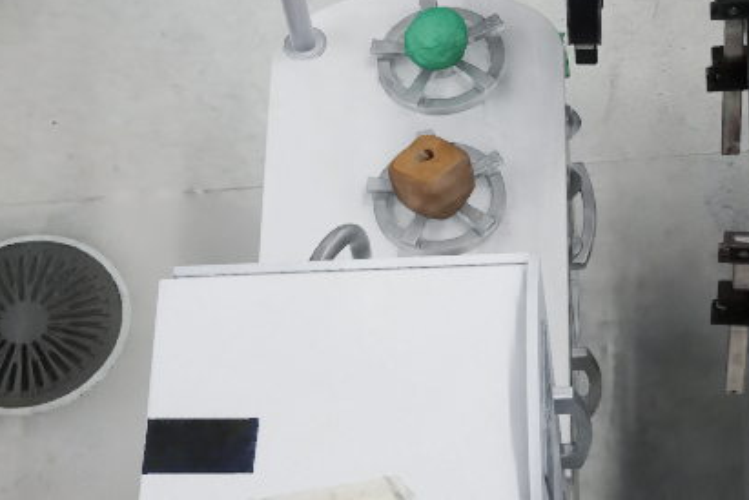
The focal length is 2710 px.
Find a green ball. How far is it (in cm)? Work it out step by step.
Position in the image: (449, 30)
Edges: (435, 5), (435, 71)
Span in the image = 71 - 5 = 66 px
Real span ≈ 6.5 cm
Depth = focal length * real span / span in the image = 2710 * 6.5 / 66 = 266.9 cm
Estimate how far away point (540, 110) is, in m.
2.722
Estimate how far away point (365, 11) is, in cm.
281.7
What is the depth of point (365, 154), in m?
2.713
